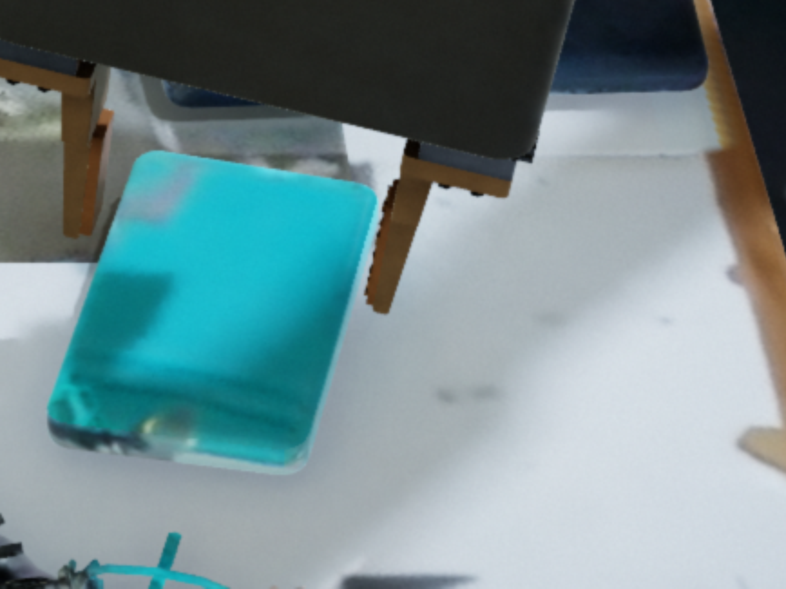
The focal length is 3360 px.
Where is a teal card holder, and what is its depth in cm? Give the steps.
Pixel: (196, 381)
Endpoints: (92, 280), (340, 352)
Size in pixels = √((340 − 92)² + (352 − 280)²) = 258 px
Physical size ≈ 7.0 cm
Depth = focal length × physical size ÷ size in pixels = 3360 × 7.0 ÷ 258 = 91.2 cm
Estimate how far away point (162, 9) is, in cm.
79.8
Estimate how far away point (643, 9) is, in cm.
98.0
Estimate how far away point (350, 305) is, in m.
0.89
